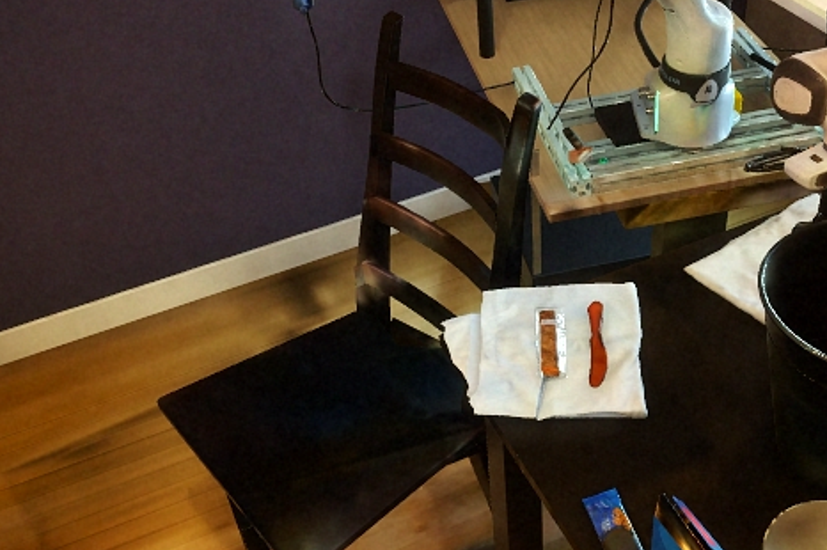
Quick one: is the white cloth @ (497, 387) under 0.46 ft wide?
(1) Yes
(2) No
2
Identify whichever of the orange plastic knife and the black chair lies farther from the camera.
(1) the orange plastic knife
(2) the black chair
2
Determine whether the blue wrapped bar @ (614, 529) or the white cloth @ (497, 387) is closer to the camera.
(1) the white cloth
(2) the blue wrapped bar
2
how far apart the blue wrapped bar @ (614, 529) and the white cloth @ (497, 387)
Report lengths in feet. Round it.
1 ft.
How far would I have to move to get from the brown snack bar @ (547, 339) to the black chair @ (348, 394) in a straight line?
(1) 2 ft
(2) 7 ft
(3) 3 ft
1
